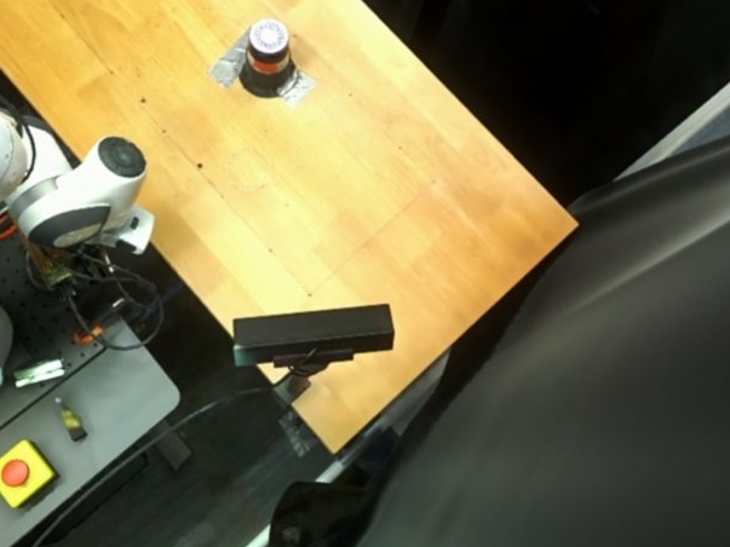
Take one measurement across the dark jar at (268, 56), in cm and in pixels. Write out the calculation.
True size ≈ 7.1 cm
Opposite edges: (247, 55), (288, 58)
Size in the image = √((288 − 247)² + (58 − 55)²) = 41 px
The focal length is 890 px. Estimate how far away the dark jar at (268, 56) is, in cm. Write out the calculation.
Depth = focal length × true size / size in the image = 890 × 7.1 / 41 = 154.1 cm
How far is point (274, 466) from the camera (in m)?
2.247
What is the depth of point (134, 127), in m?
1.570
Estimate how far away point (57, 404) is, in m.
1.409
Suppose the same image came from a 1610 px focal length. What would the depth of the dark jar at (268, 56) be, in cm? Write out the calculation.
Depth = focal length × true size / size in the image = 1610 × 7.1 / 41 = 278.8 cm
